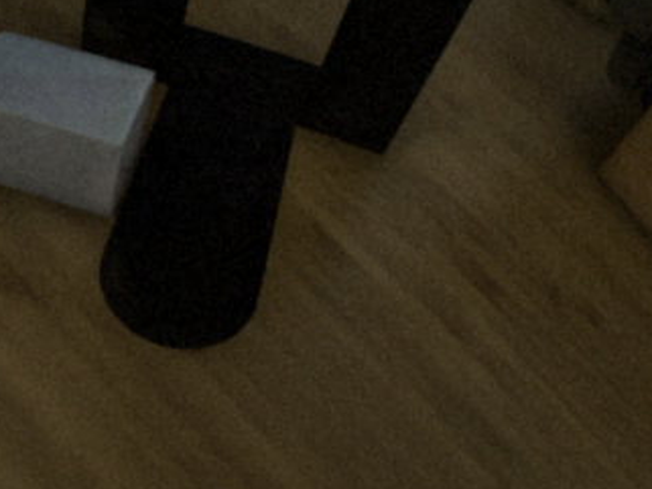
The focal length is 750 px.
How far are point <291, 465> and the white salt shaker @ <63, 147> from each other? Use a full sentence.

The real-world distance between point <291, 465> and the white salt shaker @ <63, 147> is approximately 110 millimeters.

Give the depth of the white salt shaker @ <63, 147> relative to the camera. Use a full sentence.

In this image, the depth of the white salt shaker @ <63, 147> is roughly 203 millimeters.

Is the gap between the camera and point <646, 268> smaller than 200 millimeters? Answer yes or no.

no

